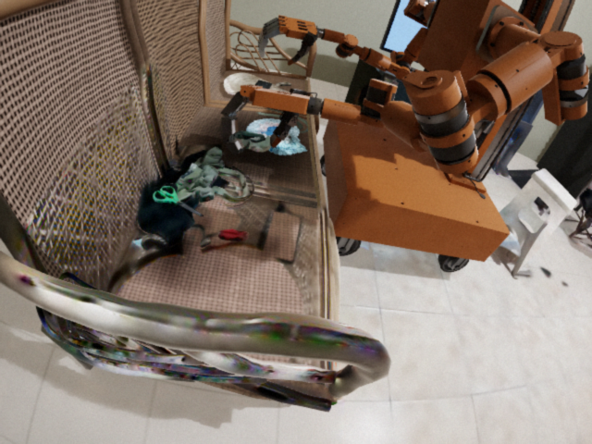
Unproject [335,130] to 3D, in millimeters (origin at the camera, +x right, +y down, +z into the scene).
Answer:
(141, -327, 1036)

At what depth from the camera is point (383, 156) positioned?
0.951 metres

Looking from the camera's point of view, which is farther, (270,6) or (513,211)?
(270,6)

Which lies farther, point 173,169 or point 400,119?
point 173,169

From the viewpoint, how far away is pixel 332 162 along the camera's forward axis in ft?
3.269

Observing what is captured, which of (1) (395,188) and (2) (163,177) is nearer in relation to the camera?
(2) (163,177)

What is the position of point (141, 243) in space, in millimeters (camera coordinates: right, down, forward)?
(-314, 44, 549)

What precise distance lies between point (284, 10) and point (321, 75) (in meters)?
0.643

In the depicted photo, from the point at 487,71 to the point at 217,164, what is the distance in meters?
0.639

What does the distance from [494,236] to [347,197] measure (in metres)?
0.547

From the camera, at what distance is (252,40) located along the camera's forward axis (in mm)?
2112

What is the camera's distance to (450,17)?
25.80 inches

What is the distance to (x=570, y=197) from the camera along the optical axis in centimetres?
99.4

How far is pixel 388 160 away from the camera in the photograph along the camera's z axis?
3.088ft

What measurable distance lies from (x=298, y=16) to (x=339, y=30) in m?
0.352

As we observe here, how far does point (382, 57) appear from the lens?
1.140 metres

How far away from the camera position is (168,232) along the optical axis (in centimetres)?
57.9
